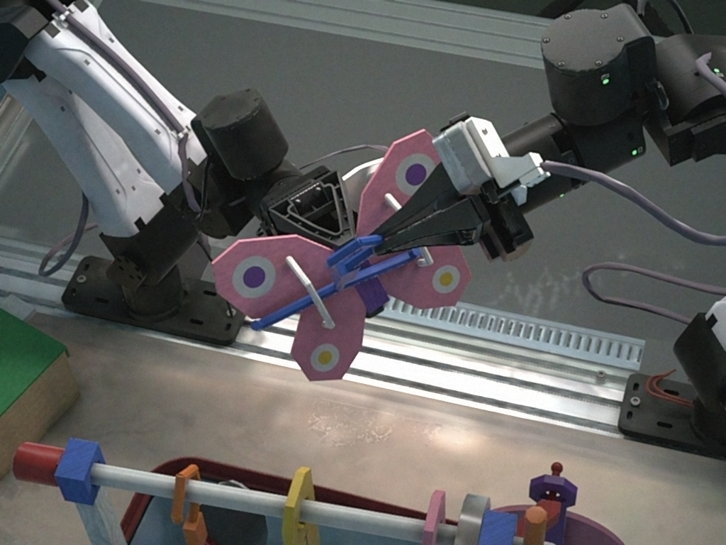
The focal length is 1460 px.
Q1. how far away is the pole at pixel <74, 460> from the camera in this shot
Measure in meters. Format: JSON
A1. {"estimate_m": 1.03}

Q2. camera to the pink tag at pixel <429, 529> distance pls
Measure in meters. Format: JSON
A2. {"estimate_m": 0.97}

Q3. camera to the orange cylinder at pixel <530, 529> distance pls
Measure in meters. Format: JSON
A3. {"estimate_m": 0.96}

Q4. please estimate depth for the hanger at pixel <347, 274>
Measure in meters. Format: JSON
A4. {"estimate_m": 1.07}

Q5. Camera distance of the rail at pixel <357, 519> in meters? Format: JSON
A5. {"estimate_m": 1.00}

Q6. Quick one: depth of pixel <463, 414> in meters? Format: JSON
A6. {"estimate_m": 1.48}

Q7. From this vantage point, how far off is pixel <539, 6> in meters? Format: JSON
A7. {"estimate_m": 3.00}

